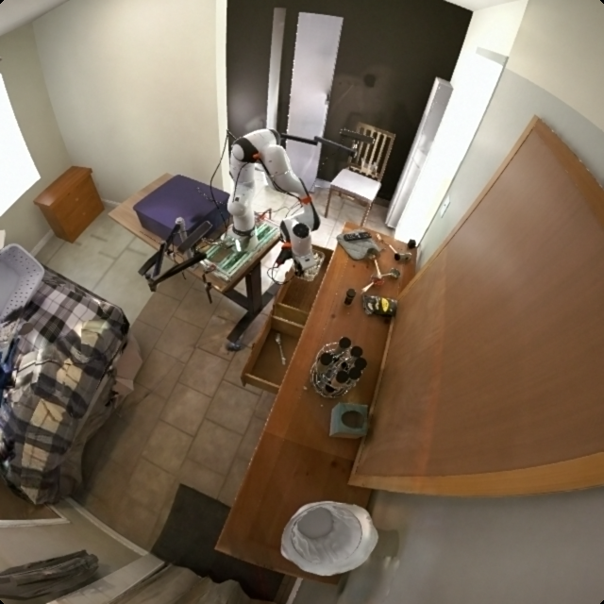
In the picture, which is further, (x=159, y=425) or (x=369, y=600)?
(x=159, y=425)

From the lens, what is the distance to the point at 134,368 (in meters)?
1.897

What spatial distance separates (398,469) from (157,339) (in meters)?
2.002

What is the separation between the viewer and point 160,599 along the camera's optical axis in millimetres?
731

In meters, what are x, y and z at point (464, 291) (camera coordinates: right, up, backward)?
(0.476, 0.032, -0.766)

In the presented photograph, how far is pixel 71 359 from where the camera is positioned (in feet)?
4.368

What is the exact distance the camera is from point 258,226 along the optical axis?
178.5cm

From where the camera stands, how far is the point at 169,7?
102.8 centimetres

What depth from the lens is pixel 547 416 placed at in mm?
315

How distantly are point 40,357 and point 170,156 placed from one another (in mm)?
1842

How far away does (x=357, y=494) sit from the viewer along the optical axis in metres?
0.938

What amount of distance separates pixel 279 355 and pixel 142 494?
1398 mm

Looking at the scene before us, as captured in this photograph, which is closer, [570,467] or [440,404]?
[570,467]

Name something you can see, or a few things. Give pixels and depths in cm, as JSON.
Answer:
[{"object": "blue tissue box", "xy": [353, 426], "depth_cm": 108.8}, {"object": "spice rack", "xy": [330, 374], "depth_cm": 119.7}, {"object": "white bin", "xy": [339, 527], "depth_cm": 79.6}]

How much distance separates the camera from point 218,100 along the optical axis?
160.5cm

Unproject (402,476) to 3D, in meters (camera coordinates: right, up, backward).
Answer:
(0.267, -0.462, -0.650)

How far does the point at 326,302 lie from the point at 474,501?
1074 millimetres

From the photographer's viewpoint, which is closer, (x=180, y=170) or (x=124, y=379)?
(x=124, y=379)
